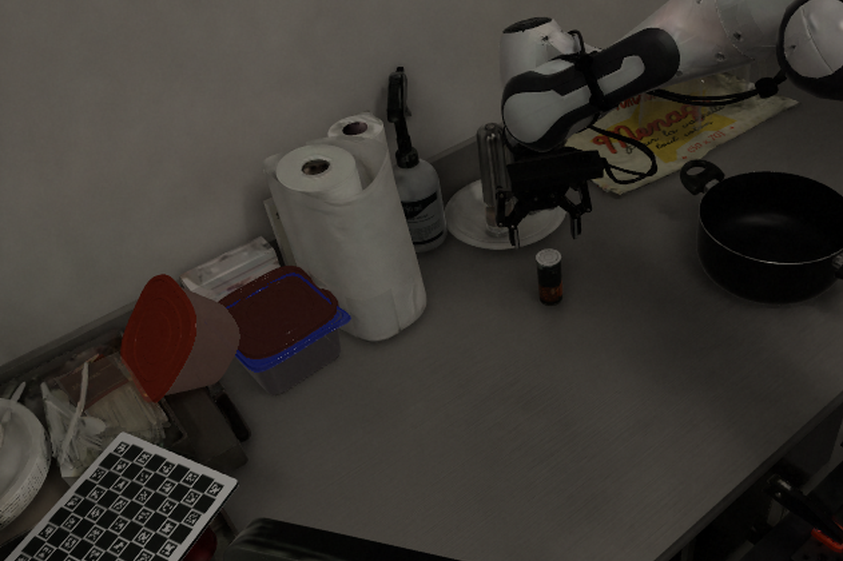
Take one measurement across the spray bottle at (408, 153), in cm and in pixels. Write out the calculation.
Actual size ≈ 30.9 cm
Edge pixels: (387, 78), (436, 246)
Size in pixels = √((436 − 387)² + (246 − 78)²) = 175 px
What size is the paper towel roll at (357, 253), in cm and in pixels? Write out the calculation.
Actual size ≈ 32.5 cm
Edge pixels: (317, 139), (387, 337)
Size in pixels = √((387 − 317)² + (337 − 139)²) = 210 px
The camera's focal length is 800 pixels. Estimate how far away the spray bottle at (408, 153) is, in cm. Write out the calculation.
Depth = focal length × actual size / size in pixels = 800 × 30.9 / 175 = 141.3 cm
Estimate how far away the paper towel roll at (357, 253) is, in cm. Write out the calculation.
Depth = focal length × actual size / size in pixels = 800 × 32.5 / 210 = 123.8 cm
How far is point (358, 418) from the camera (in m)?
1.160
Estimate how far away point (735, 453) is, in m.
1.068
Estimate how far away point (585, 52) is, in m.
1.007
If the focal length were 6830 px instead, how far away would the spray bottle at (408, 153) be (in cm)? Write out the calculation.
Depth = focal length × actual size / size in pixels = 6830 × 30.9 / 175 = 1206.0 cm
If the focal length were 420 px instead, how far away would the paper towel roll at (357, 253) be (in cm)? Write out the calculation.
Depth = focal length × actual size / size in pixels = 420 × 32.5 / 210 = 65.0 cm
